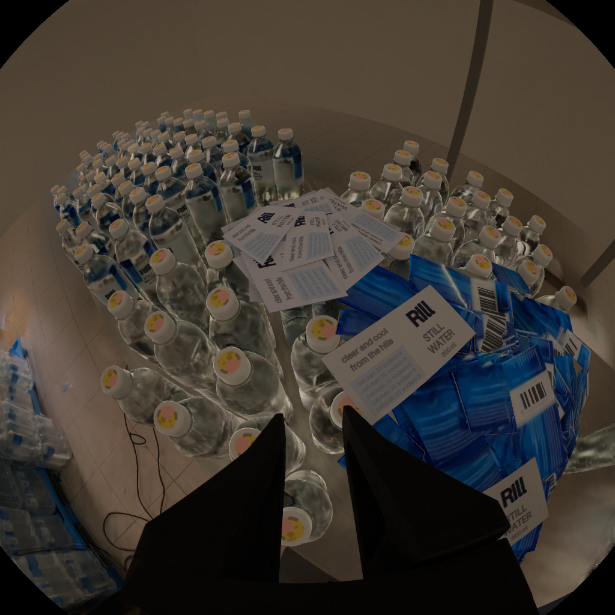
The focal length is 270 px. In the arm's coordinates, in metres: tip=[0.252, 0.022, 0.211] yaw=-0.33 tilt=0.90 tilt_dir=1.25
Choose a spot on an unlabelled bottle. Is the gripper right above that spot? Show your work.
Unlabelled bottle: at (259, 386)
Spot straight below the gripper: (316, 445)
Gap right in the picture ≈ -0.046 m
Gap up in the picture ≈ 0.045 m
Picture right, in the arm's axes = (cos(yaw), sin(yaw)) = (cos(-0.33), sin(-0.33)) = (0.946, -0.324)
Picture up, in the arm's axes = (-sin(yaw), cos(yaw)) = (0.324, 0.946)
Move = gap right × picture right + gap up × picture up = -0.046 × (0.946, -0.324) + 0.045 × (0.324, 0.946) = (-0.029, 0.057) m
Target = tip + move = (0.252, 0.022) + (-0.029, 0.057) = (0.223, 0.079) m
Distance to move = √((-0.029)² + 0.057²) = 0.064 m
Lined up (within 0.02 m)? 0.064 ≥ 0.02, so no
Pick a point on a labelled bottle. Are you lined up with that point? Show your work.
Labelled bottle: at (207, 209)
Spot straight below the gripper: (316, 445)
Gap right in the picture ≈ -0.167 m
Gap up in the picture ≈ 0.358 m
Picture right, in the arm's axes = (cos(yaw), sin(yaw)) = (cos(-0.33), sin(-0.33)) = (0.946, -0.324)
Picture up, in the arm's axes = (-sin(yaw), cos(yaw)) = (0.324, 0.946)
Move = gap right × picture right + gap up × picture up = -0.167 × (0.946, -0.324) + 0.358 × (0.324, 0.946) = (-0.042, 0.393) m
Target = tip + move = (0.252, 0.022) + (-0.042, 0.393) = (0.210, 0.415) m
Distance to move = √((-0.042)² + 0.393²) = 0.395 m
Lined up (within 0.02 m)? 0.395 ≥ 0.02, so no
